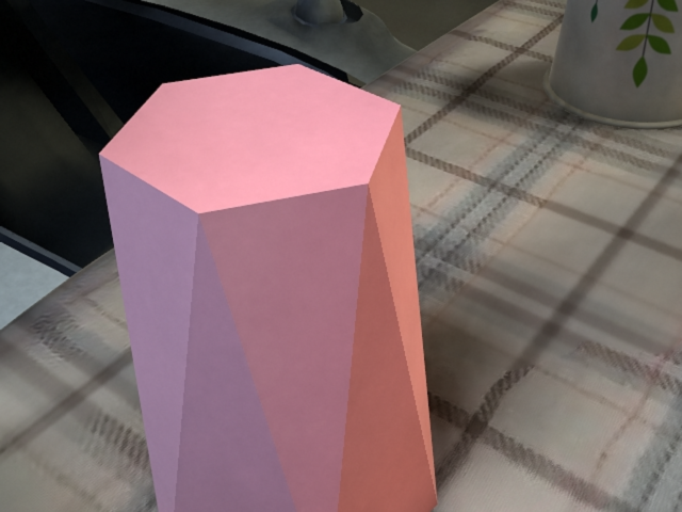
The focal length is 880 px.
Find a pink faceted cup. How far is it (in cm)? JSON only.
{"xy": [245, 280], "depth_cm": 14.5}
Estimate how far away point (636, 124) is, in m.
0.347
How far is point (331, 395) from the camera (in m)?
0.161
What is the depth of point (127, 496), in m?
0.213
